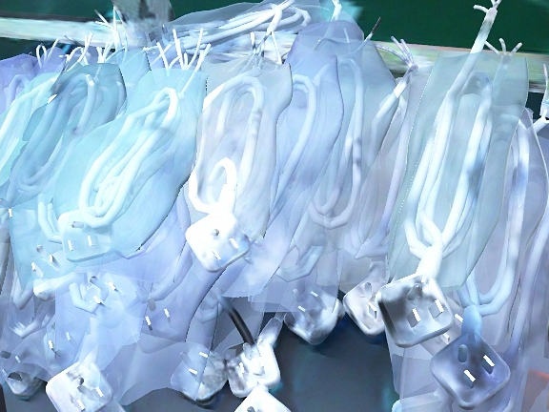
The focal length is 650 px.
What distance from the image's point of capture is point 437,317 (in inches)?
13.24

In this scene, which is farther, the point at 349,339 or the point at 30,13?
the point at 30,13

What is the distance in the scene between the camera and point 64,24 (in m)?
0.746

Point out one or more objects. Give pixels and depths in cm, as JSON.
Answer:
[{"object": "bagged white cord", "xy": [426, 210], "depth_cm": 36.4}]

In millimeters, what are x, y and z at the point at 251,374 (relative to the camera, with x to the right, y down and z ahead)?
(-15, 111, 428)

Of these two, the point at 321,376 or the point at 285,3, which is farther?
the point at 285,3

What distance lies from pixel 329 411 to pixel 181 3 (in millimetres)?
515

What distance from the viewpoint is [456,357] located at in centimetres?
35.7

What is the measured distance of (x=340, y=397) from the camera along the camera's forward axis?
41.9 cm

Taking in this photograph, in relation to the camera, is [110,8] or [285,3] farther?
[110,8]

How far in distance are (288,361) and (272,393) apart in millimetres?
24

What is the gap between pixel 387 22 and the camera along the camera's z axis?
0.650 metres

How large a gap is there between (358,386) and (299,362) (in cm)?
4.3

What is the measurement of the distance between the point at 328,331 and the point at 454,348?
0.094m

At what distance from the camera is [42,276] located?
443 millimetres

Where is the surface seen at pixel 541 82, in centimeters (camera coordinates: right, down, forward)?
(22.0, -10.1, 53.4)

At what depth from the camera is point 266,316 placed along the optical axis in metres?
0.467

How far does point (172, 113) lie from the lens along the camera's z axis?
1.542 ft
